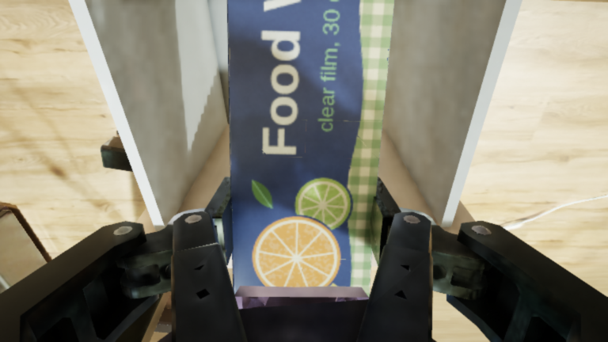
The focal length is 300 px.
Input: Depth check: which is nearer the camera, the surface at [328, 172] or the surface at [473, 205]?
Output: surface at [328, 172]
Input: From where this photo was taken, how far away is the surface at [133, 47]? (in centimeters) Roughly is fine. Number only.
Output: 21
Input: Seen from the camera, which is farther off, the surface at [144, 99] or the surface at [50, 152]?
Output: surface at [50, 152]
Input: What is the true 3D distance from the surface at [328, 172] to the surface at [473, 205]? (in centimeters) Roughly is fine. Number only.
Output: 115
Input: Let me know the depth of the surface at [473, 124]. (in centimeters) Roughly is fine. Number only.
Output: 20
